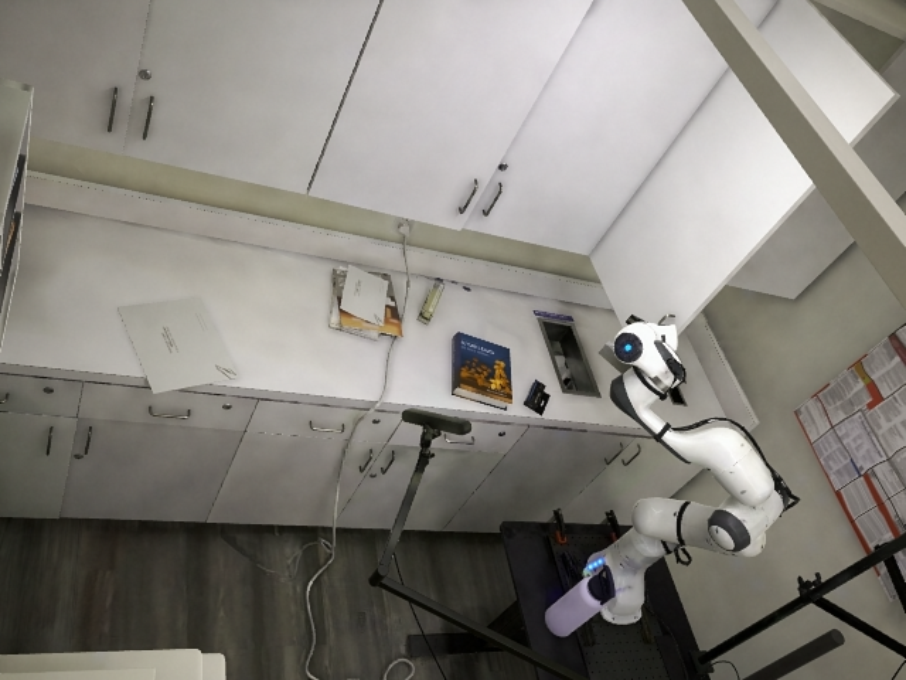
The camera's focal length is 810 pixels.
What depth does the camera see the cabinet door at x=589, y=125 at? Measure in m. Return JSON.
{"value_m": 2.10}
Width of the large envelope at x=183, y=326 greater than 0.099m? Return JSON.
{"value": true}
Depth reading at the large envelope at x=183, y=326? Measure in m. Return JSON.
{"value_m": 2.26}
